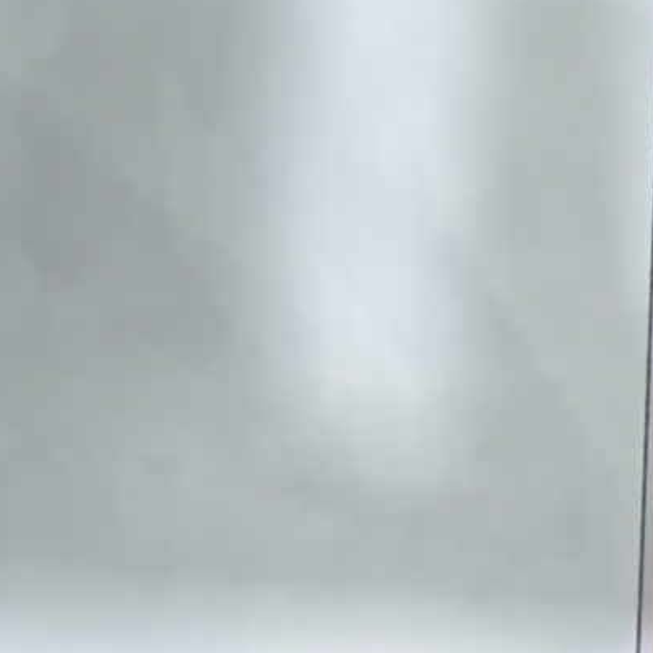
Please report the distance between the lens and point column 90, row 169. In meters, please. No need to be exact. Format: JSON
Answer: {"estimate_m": 0.10}
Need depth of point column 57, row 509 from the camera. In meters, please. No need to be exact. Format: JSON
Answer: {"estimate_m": 0.10}
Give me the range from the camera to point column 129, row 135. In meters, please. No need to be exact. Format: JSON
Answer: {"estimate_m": 0.10}
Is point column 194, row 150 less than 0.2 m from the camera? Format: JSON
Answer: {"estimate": true}
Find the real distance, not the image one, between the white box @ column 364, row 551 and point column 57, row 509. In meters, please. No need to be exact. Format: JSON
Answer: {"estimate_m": 0.03}
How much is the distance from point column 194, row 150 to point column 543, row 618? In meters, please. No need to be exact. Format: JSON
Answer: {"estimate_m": 0.06}
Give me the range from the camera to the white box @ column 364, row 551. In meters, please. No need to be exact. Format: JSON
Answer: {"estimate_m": 0.10}
